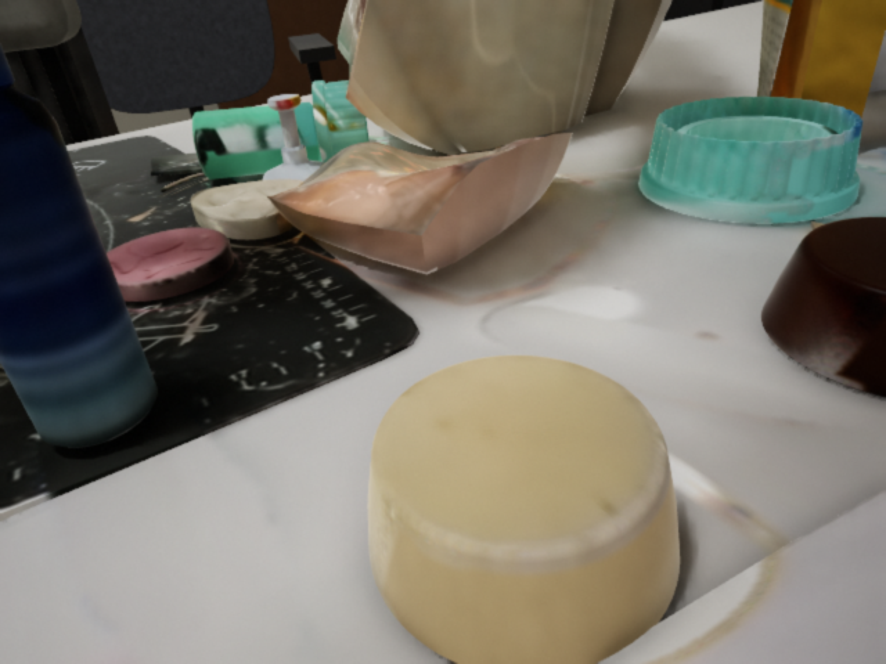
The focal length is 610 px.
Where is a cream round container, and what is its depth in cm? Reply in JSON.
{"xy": [483, 563], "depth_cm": 9.8}
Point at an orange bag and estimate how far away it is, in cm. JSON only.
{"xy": [404, 231], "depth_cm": 21.8}
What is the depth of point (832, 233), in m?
0.18
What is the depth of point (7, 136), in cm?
12.7
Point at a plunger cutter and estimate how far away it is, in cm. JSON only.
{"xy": [299, 161], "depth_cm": 32.7}
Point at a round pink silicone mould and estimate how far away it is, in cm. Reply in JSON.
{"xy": [179, 260], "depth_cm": 25.1}
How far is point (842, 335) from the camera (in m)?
0.16
